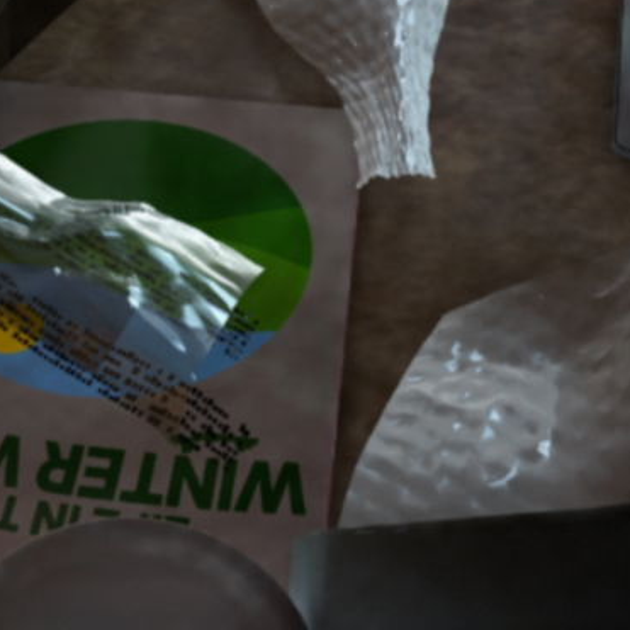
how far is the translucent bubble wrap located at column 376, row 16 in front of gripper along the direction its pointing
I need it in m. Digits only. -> 0.348
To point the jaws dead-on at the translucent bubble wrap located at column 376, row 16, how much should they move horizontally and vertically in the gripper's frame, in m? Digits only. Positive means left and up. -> (-0.082, -0.061)
